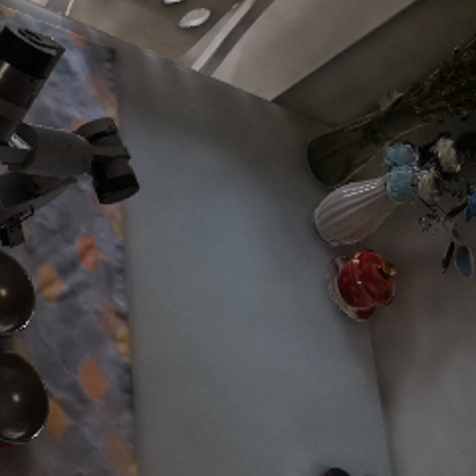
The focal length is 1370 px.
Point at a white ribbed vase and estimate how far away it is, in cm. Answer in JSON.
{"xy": [336, 227], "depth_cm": 232.1}
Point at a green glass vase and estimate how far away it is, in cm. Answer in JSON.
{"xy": [379, 129], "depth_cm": 234.2}
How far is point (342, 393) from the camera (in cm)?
222.9
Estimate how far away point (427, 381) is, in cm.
221.6
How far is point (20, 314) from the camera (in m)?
1.82
